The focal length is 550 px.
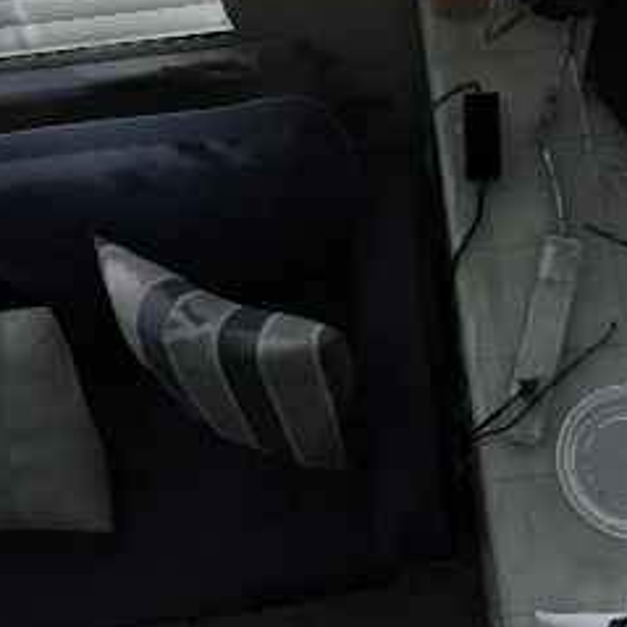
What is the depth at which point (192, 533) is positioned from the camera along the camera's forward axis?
1170mm

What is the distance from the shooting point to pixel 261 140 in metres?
1.04

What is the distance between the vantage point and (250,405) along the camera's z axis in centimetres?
97.6

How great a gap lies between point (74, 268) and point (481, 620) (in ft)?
4.05

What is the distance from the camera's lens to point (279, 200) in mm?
1064

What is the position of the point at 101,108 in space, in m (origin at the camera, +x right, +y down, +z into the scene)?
(-0.391, -0.382, 1.348)

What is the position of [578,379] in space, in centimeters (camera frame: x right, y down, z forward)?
(32.5, 7.7, 61.8)

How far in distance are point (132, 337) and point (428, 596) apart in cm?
99.6

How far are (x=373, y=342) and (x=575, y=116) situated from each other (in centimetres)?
51.0

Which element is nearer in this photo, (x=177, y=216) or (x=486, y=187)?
(x=486, y=187)

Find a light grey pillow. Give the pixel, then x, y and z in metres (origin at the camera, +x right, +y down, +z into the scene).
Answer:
(24,358), at (-0.492, 0.100, 1.144)

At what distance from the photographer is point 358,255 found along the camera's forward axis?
1.15 metres

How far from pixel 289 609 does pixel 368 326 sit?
88.9 centimetres

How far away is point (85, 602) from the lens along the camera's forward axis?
116.4 centimetres

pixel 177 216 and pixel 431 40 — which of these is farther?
pixel 177 216

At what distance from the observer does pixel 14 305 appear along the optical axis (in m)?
1.35

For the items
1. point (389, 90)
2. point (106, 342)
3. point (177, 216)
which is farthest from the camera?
point (106, 342)

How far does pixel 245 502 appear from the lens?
1.17 meters
